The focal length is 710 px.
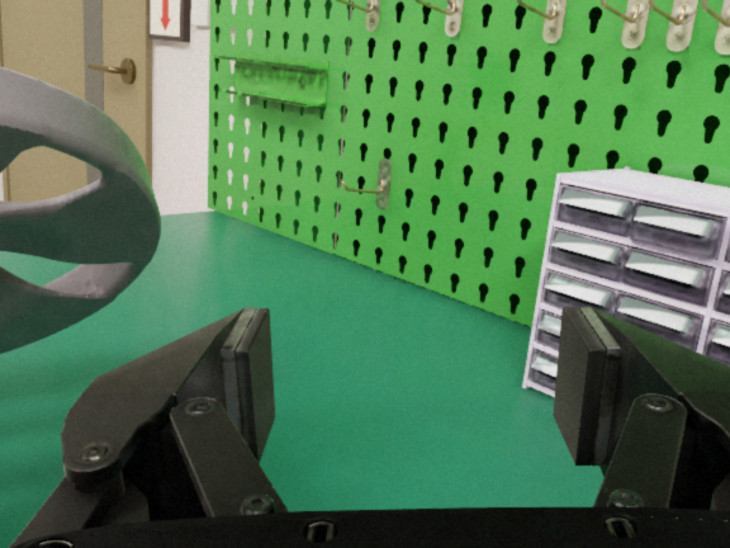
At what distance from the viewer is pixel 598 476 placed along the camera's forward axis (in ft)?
1.902

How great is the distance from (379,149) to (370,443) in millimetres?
553

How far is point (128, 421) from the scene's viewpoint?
3.84 inches

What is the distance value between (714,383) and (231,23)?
128.0 centimetres

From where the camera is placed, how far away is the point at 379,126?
1.041 meters

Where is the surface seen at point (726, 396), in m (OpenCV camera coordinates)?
(0.052, 0.018, 0.101)

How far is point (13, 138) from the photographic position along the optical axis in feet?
1.121

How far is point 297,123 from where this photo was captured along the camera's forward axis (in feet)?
3.858

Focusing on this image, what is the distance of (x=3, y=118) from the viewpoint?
331 millimetres

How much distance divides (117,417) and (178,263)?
0.985 metres

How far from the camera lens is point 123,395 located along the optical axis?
0.342 feet

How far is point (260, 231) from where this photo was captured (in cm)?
128.2

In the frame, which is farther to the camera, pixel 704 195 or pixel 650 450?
pixel 704 195

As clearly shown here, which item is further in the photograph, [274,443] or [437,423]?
[437,423]

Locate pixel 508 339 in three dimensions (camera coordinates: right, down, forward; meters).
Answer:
(0.177, 0.080, 0.867)

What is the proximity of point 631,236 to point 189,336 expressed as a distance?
56.5 centimetres

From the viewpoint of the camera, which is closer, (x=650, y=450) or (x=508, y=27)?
(x=650, y=450)
